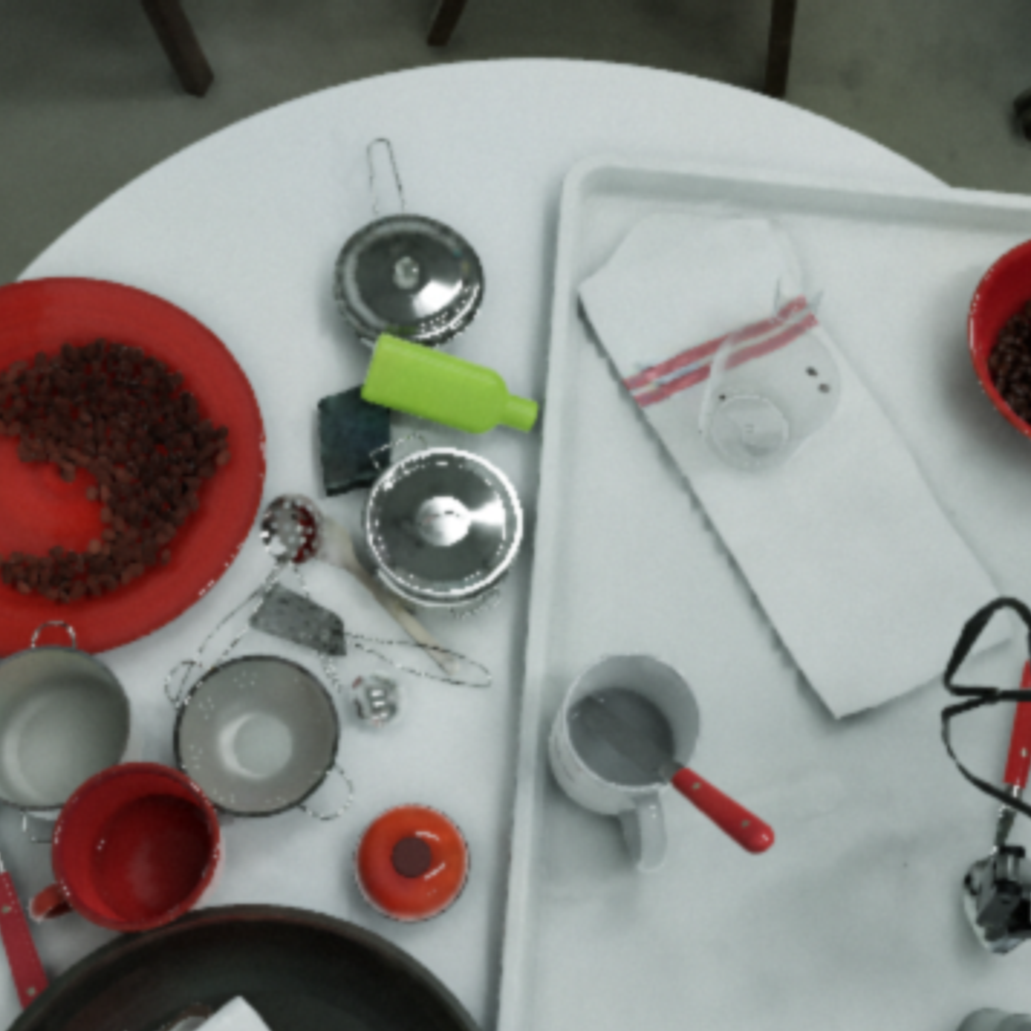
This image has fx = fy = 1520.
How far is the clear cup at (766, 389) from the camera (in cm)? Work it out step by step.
Real size ≈ 10.0 cm
Edge pixels: (710, 451), (816, 335)
Apparent size = √((816 - 710)² + (451 - 335)²) = 157 px
Depth = focal length × real size / apparent size = 1520 × 10.0 / 157 = 96.8 cm
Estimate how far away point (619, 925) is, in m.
0.911
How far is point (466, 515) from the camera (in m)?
0.948
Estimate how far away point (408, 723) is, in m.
0.946
